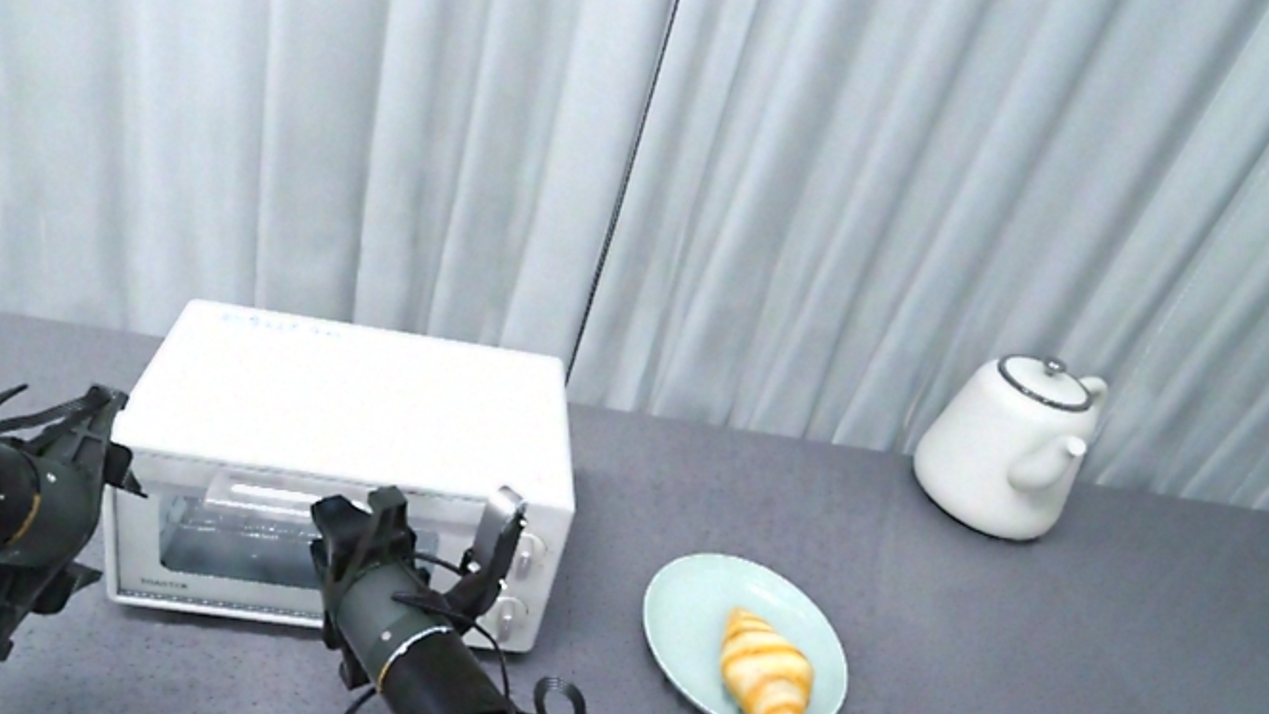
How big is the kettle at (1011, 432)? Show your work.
Physical size ~ 22.7 cm
Endpoints: (965, 525), (1050, 356)
Apparent size = sqrt((1050 - 965)**2 + (525 - 356)**2) = 189 px
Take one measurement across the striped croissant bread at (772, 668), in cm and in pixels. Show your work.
Physical size ~ 7.3 cm
Endpoints: (735, 698), (799, 649)
Apparent size = sqrt((799 - 735)**2 + (698 - 649)**2) = 81 px
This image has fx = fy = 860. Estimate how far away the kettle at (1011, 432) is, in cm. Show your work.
Depth = focal length * physical size / apparent size = 860 * 22.7 / 189 = 103.3 cm
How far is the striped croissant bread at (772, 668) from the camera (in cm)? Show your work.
Depth = focal length * physical size / apparent size = 860 * 7.3 / 81 = 77.5 cm
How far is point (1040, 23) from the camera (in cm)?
89.9
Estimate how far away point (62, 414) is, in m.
0.436
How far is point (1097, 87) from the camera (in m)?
0.967
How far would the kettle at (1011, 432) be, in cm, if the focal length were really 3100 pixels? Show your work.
Depth = focal length * physical size / apparent size = 3100 * 22.7 / 189 = 372.3 cm
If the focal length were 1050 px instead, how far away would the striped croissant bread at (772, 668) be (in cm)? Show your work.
Depth = focal length * physical size / apparent size = 1050 * 7.3 / 81 = 94.6 cm
